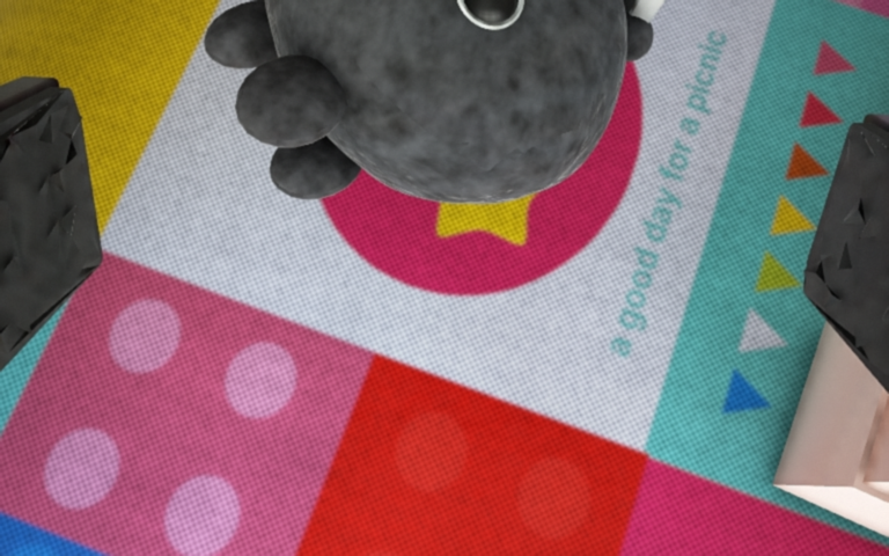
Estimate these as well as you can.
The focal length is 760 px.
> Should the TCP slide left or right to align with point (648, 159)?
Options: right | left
right
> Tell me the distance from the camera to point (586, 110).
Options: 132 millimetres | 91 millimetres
132 millimetres
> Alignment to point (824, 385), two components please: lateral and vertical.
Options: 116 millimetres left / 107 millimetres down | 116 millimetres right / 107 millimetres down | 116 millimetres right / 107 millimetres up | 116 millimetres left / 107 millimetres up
116 millimetres right / 107 millimetres down
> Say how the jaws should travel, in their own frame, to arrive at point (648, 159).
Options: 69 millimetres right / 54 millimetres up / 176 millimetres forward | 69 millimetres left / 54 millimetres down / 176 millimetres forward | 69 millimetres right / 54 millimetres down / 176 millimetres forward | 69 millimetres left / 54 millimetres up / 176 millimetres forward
69 millimetres right / 54 millimetres down / 176 millimetres forward
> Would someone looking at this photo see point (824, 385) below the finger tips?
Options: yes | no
yes
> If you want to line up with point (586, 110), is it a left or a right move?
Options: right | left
right
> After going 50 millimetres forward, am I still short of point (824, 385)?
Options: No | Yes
Yes
